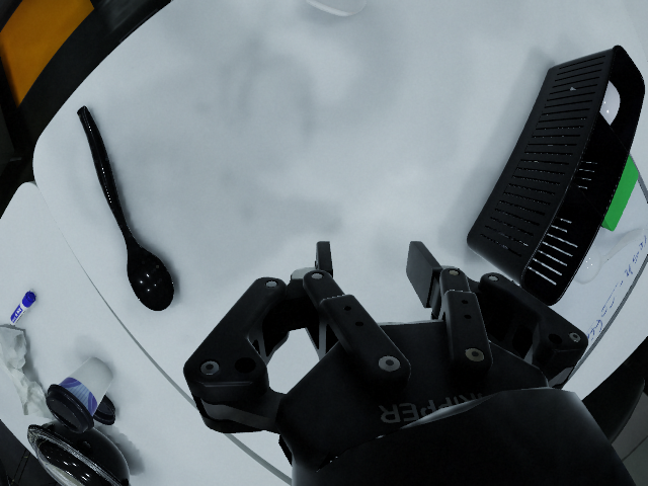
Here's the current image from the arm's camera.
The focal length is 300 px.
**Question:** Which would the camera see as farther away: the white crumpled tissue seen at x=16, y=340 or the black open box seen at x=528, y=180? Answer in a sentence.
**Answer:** I think the white crumpled tissue.

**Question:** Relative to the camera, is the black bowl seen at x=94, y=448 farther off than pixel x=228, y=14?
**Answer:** yes

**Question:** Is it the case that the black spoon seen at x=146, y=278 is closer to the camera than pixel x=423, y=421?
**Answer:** no

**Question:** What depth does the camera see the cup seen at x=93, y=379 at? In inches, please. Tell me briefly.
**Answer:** Maybe 12.2 inches.

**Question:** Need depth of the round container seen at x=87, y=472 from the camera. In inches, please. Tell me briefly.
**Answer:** Approximately 11.7 inches.

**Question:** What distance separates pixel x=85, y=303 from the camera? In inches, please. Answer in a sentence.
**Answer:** I'd estimate 12.6 inches.

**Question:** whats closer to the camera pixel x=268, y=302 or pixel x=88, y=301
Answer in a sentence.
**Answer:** Pixel x=268, y=302 is the nearer one.

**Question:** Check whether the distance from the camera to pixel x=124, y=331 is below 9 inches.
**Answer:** no

